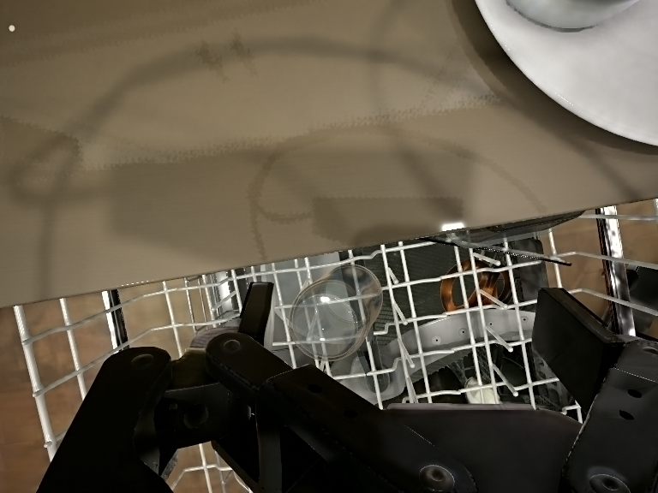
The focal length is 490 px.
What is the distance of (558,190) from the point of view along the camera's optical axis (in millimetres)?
209

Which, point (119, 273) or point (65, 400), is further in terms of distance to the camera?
point (65, 400)

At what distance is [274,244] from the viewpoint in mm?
217

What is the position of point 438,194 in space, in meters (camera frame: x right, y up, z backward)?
(0.047, 0.023, -0.212)

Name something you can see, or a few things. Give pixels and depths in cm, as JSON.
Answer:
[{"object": "dark utensil", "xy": [559, 260], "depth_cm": 50.4}, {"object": "dishwasher rack", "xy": [420, 347], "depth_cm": 54.3}, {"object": "tumbler", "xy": [348, 318], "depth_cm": 38.3}]

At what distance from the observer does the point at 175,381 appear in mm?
108

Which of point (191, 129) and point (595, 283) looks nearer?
point (191, 129)

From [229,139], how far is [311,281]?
0.316 metres

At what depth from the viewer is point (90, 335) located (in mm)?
1176

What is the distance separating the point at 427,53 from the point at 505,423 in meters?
0.164

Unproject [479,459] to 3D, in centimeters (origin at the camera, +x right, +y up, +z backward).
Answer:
(2.6, -3.7, -8.4)

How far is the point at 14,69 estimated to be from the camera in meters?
0.220

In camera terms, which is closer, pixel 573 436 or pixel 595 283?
pixel 573 436

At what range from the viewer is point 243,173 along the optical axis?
21.6 cm

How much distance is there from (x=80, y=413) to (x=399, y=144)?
0.163 metres

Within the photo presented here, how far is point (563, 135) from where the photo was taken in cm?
20.8

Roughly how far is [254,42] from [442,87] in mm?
84

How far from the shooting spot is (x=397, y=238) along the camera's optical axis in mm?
214
